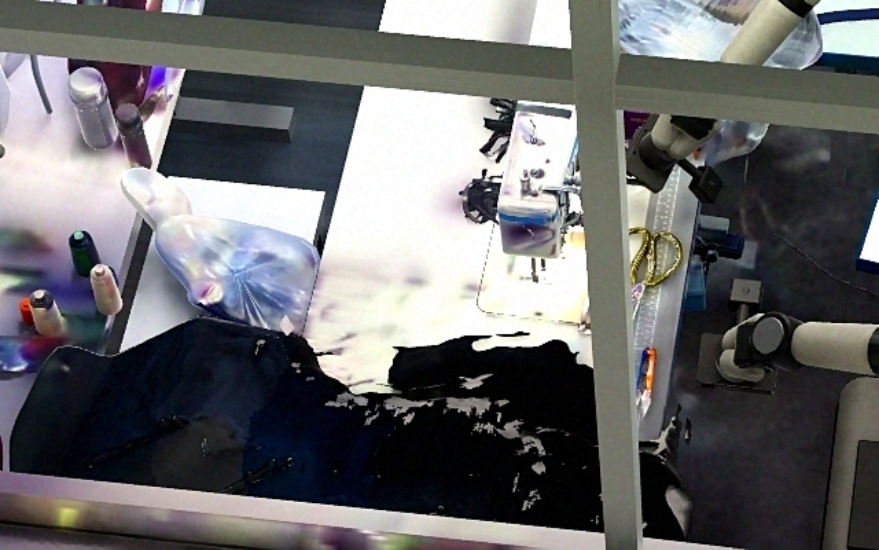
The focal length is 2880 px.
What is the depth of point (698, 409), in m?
4.919
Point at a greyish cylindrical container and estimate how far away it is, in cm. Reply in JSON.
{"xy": [98, 113], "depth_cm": 431.2}
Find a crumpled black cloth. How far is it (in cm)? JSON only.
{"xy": [324, 432], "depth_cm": 394.8}
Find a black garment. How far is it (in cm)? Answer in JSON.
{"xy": [529, 400], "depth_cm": 406.3}
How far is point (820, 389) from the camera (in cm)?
492.1
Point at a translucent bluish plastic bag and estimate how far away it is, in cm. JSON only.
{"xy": [250, 267], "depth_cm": 421.0}
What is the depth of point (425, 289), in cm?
419.7
